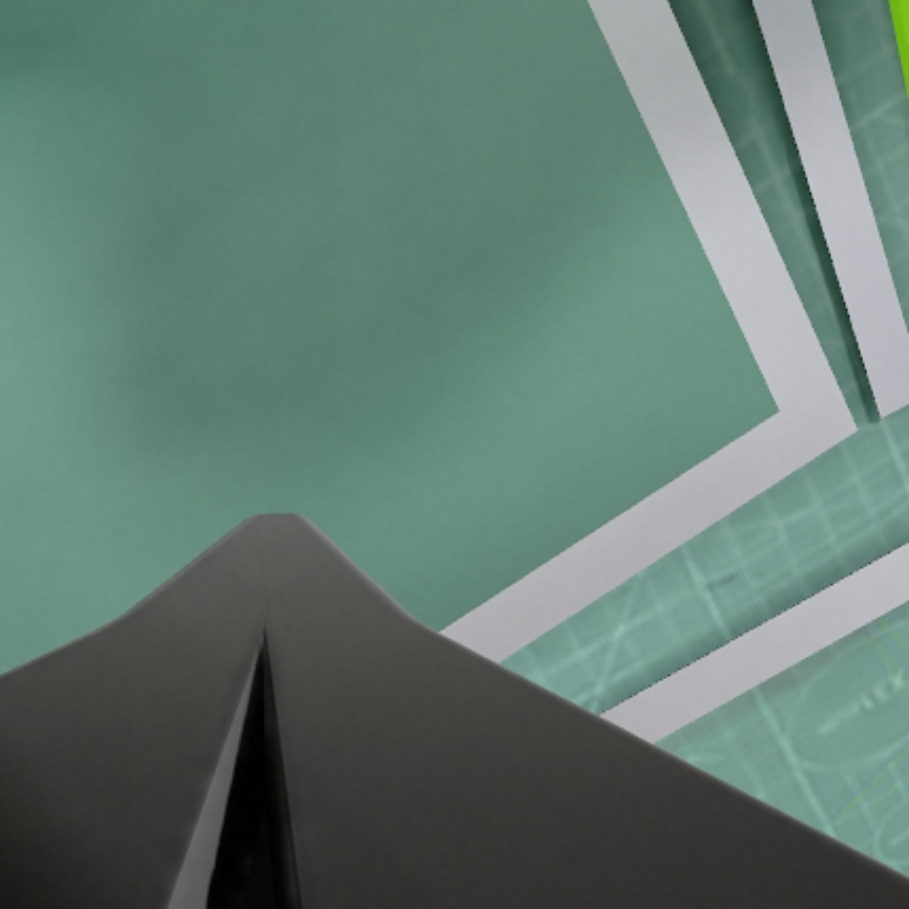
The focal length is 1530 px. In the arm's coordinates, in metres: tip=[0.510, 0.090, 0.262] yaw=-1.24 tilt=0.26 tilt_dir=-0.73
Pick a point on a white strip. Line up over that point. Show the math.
White strip: pixel (789, 639)
Where the gripper would land: (65, 171)
Gap right in the picture: about 0.151 m
Gap up in the picture: about -0.109 m
Picture right, in the arm's axes = (cos(yaw), sin(yaw)) = (cos(-1.24), sin(-1.24)) = (0.325, -0.946)
Picture up, in the arm's axes = (-sin(yaw), cos(yaw)) = (0.946, 0.325)
Move = gap right * picture right + gap up * picture up = 0.151 * (0.325, -0.946) + (-0.109) * (0.946, 0.325) = (-0.054, -0.178) m
New position = tip + move = (0.510, 0.090) + (-0.054, -0.178) = (0.456, -0.088) m
Distance to move = sqrt((-0.054)^2 + (-0.178)^2) = 0.186 m
Lined up before moving (within 0.02 m)? 0.186 >= 0.02, so no
